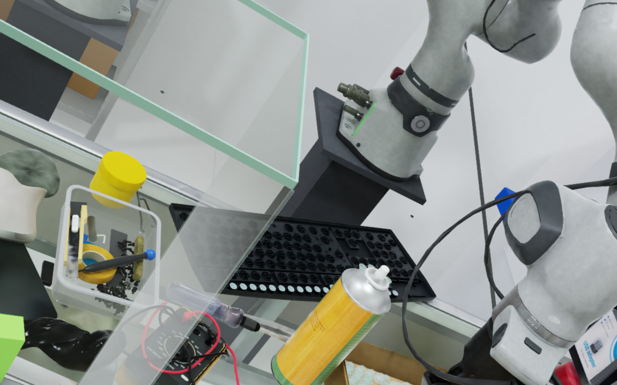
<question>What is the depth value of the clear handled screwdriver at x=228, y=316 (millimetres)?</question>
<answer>952</answer>
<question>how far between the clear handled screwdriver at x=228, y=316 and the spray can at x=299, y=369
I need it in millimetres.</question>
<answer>105</answer>
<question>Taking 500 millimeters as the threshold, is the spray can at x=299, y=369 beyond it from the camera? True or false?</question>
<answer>True</answer>
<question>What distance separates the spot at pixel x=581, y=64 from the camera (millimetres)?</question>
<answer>963</answer>
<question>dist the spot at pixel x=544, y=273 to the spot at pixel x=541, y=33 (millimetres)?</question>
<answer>598</answer>
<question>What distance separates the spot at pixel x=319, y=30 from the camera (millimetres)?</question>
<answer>2809</answer>
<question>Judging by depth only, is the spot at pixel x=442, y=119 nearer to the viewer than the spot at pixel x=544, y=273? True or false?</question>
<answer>False</answer>
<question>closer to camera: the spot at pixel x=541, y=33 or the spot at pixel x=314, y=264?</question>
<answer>spot at pixel x=314, y=264</answer>
